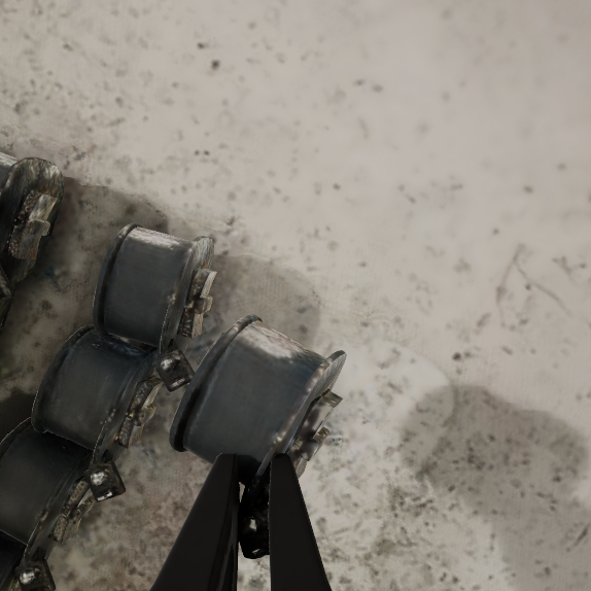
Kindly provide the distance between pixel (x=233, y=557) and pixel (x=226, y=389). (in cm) 2.9 cm
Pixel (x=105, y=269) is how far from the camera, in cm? 15.9 cm
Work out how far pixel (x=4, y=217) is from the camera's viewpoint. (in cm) 16.3 cm
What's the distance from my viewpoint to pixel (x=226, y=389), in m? 0.119 m
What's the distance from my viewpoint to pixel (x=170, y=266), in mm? 162 mm
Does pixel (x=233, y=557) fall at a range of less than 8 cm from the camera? no
